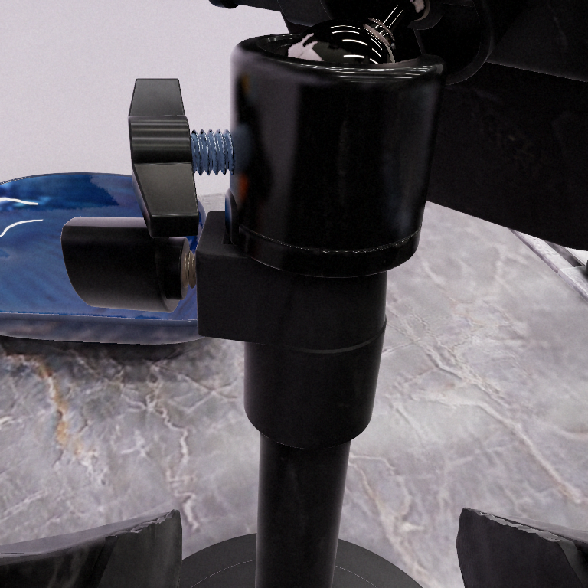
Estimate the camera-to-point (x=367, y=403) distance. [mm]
100 millimetres.
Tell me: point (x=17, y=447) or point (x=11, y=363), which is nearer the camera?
Point (x=17, y=447) is in front.
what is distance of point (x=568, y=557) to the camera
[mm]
It's 76 millimetres away.
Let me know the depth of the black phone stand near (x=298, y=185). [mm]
Estimated at 75 millimetres.
